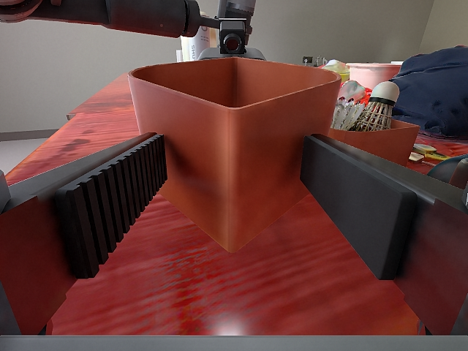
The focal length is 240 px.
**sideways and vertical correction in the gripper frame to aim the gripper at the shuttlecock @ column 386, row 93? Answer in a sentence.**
To center the shuttlecock @ column 386, row 93 on the tool axis, the gripper moves 163 millimeters right and 26 millimeters up.

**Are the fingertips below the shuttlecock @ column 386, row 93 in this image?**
Yes.

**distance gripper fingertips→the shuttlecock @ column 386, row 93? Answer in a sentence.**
From the end effector fingertips to the shuttlecock @ column 386, row 93 it is 229 millimeters.

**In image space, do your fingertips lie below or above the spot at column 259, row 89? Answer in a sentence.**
In the 2D image, the fingertips are below the spot at column 259, row 89.

